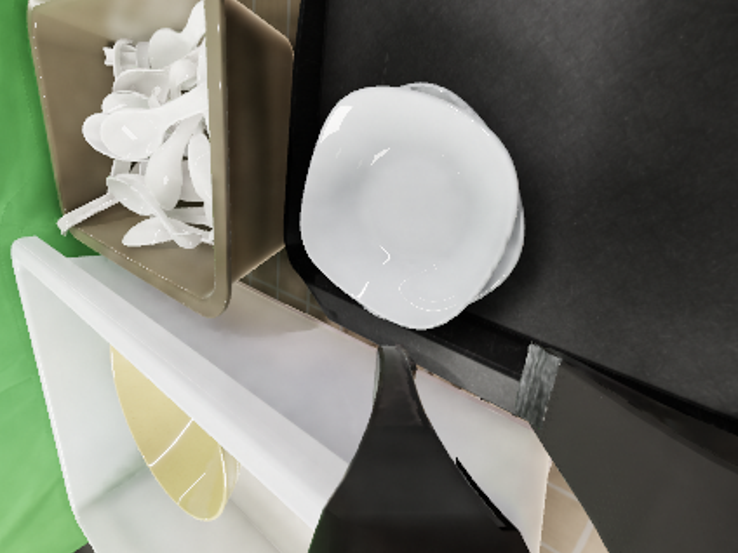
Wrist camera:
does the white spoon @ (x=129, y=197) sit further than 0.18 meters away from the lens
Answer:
yep
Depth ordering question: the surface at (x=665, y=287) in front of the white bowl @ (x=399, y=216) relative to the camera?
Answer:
yep
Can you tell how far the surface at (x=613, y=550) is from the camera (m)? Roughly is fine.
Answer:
0.09 meters
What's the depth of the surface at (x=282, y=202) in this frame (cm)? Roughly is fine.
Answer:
30 centimeters
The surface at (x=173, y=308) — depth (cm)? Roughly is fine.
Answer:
30 centimeters
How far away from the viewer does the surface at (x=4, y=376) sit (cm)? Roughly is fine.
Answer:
40 centimeters
